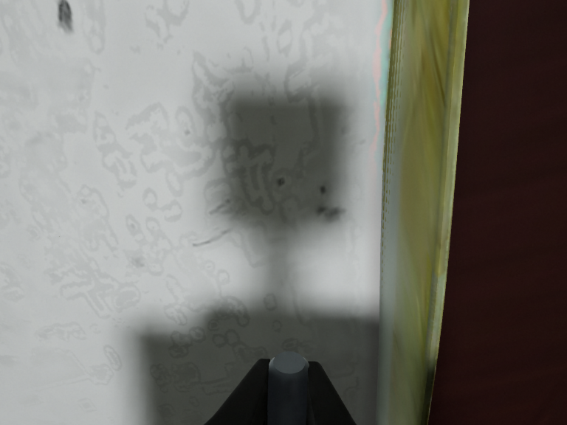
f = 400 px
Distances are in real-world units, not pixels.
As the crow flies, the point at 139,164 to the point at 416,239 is 8.2 centimetres.
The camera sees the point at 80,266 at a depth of 13.2 centimetres.
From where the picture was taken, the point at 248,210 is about 12.4 centimetres away.
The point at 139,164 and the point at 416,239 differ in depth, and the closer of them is the point at 416,239.
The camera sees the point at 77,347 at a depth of 14.2 centimetres.
